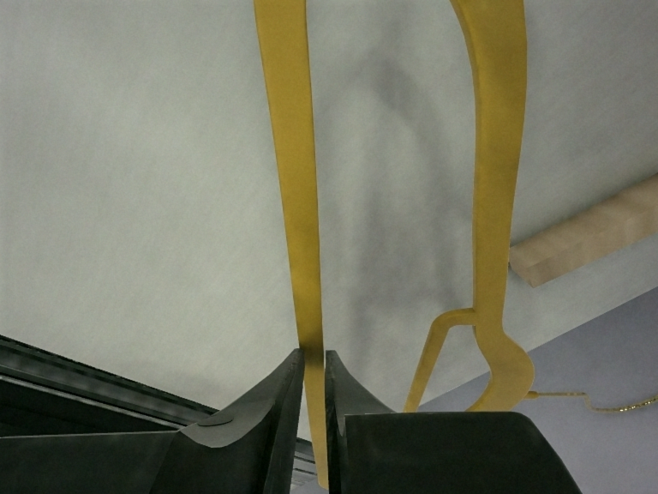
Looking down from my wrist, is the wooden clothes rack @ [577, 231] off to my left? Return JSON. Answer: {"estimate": false}
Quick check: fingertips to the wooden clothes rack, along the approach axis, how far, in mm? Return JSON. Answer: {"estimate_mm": 39}
